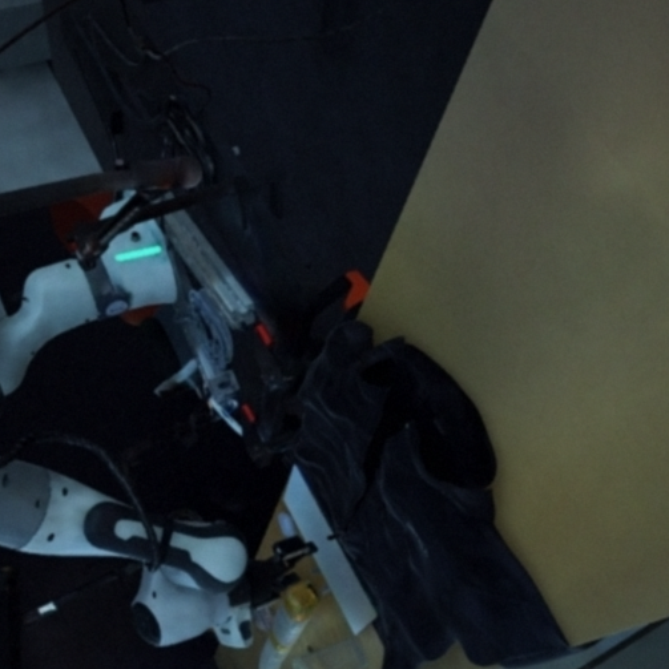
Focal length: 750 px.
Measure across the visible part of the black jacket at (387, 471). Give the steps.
Real size: about 43.9 cm
Edge pixels: (321, 353), (494, 664)
Apparent size = sqrt((494 - 321)^2 + (664 - 353)^2) = 356 px
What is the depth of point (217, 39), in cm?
113.2
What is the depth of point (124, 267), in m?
1.254
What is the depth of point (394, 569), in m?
1.067
